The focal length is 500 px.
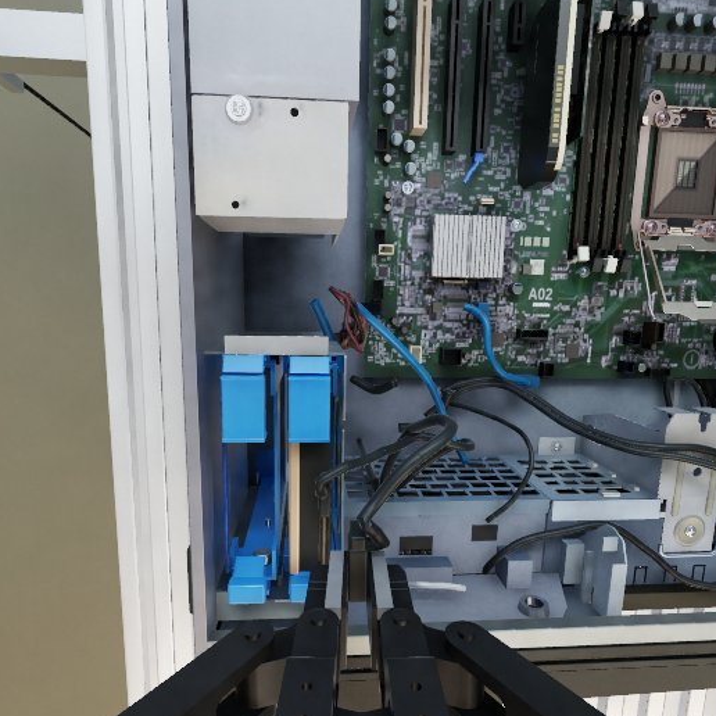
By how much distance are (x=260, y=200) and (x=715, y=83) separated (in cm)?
35.4

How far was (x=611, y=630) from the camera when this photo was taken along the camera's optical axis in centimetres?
24.1

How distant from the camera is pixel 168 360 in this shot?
1.226 feet

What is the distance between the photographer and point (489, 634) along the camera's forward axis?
136mm

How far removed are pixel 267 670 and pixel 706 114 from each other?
439 millimetres

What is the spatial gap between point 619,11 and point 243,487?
399 millimetres

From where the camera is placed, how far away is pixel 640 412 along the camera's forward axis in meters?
0.40

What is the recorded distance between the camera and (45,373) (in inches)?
45.29

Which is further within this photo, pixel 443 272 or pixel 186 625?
pixel 186 625

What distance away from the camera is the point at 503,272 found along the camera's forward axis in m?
0.37

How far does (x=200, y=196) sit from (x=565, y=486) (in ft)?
0.91

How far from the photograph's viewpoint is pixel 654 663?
24.3 cm

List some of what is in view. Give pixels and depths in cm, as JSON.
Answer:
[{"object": "caddy", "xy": [256, 576], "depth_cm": 22.8}, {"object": "black wire", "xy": [387, 451], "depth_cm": 22.5}, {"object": "graphics card", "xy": [550, 67], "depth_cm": 29.7}]

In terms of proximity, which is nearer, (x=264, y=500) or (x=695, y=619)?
(x=695, y=619)

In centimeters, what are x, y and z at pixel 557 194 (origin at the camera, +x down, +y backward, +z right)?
(-11.3, -36.7, 14.0)

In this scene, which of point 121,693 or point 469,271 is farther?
point 121,693

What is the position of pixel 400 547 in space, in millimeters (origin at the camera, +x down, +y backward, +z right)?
(116, -299, 26)

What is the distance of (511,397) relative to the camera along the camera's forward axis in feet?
1.28
